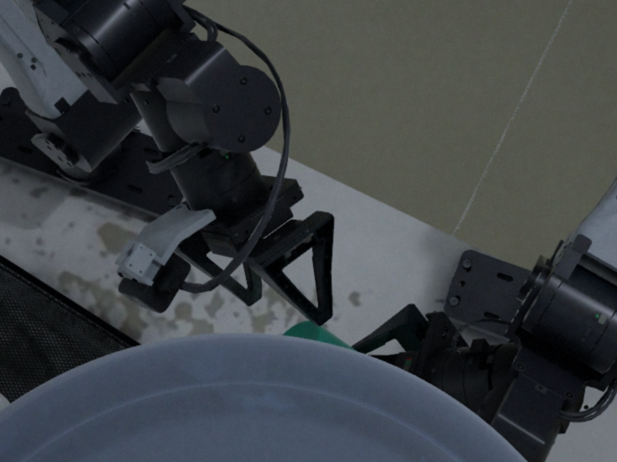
**Which is closest to the camera between the point at (200, 102) and the point at (365, 209)? Tell me briefly.**
The point at (200, 102).

**Say which is more distant from the camera: the point at (379, 254) or the point at (448, 360). Answer in a sentence.**
That would be the point at (379, 254).

**Camera-to-point at (92, 210) range? Answer in a sentence.**
It's 131 cm away.

